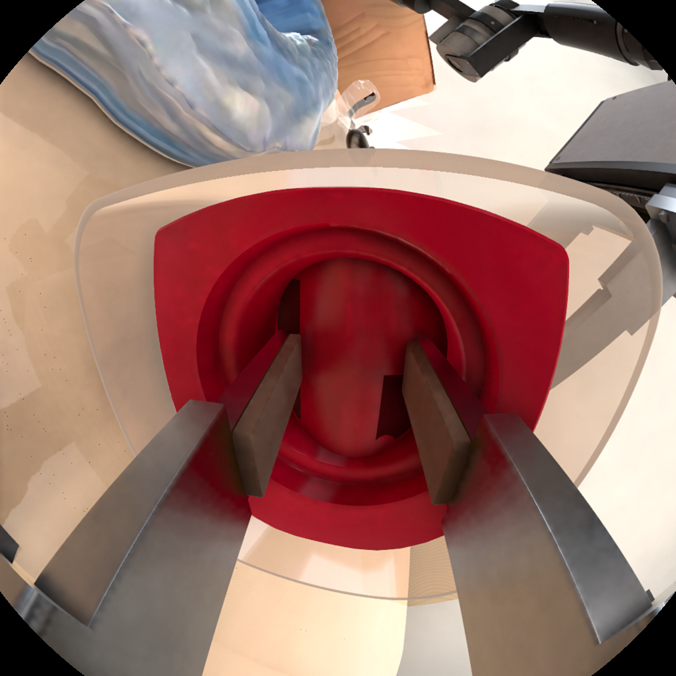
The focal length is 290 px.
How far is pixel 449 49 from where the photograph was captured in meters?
0.225

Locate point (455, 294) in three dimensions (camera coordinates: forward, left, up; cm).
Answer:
(6.1, -2.6, 1.0)

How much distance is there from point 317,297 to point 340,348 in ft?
0.051

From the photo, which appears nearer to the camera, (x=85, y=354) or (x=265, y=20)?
(x=85, y=354)

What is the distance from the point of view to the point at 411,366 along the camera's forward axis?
71 mm

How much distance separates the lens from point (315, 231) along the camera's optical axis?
0.063 m

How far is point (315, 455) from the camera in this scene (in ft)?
0.297

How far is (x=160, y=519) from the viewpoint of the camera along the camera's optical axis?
0.020 meters

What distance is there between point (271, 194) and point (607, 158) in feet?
0.468

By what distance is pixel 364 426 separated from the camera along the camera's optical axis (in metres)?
0.087

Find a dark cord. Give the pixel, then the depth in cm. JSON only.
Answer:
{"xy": [357, 106], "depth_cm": 35.9}

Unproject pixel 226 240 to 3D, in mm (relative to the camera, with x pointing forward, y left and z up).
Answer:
(58, 24, 21)

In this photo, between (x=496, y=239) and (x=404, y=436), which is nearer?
(x=496, y=239)

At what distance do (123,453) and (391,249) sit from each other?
0.093 meters

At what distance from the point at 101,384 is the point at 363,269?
0.263ft

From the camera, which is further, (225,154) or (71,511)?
(225,154)

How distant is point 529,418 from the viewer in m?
0.053

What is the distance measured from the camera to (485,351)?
0.063 meters
